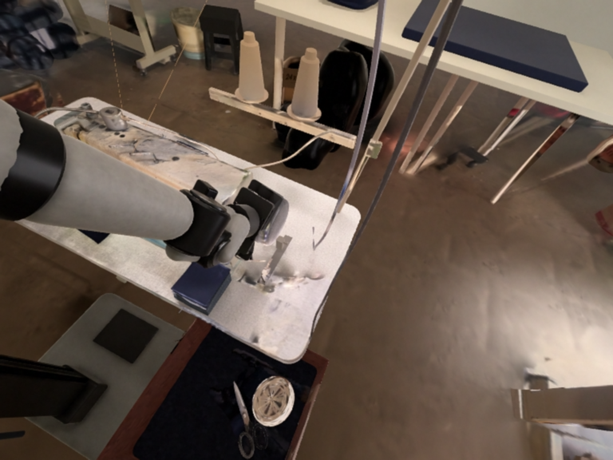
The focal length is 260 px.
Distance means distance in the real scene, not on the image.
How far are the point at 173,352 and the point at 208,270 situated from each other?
230mm

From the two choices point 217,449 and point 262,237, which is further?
point 217,449

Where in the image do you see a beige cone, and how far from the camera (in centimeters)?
[298, 116], 64.1 centimeters

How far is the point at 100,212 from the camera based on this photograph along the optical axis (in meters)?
0.18

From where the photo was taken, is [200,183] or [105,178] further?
[200,183]

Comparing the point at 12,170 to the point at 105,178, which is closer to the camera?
the point at 12,170

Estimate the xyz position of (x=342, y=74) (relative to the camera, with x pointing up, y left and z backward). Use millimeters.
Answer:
(1028, -240, -1729)

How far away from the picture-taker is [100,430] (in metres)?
0.92

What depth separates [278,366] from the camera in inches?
29.67

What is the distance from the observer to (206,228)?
11.05 inches

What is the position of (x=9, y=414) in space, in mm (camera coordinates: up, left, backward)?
(-485, 778, -685)

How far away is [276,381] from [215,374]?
19.2 cm

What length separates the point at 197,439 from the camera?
0.64 meters

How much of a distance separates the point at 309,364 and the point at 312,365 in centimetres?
1.1

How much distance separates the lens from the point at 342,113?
6.213ft

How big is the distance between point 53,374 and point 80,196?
0.97 metres

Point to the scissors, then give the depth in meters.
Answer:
(241, 408), 0.640 meters

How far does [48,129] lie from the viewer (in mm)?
152

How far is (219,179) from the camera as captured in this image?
21.32 inches
